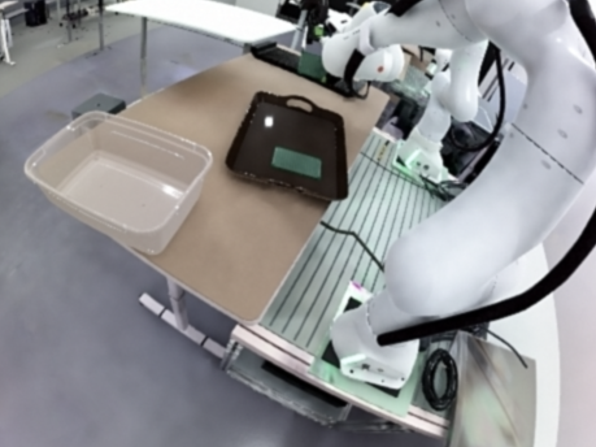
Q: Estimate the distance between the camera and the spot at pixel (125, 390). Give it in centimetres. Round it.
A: 97
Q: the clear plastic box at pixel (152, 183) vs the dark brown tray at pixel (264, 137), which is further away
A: dark brown tray
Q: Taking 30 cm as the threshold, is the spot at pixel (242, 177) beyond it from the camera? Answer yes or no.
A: yes
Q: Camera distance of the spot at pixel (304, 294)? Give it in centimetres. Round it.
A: 65
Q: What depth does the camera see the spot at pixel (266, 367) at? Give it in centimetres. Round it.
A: 105
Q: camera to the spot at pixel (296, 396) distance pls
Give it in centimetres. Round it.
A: 107
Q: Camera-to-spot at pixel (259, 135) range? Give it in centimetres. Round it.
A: 73
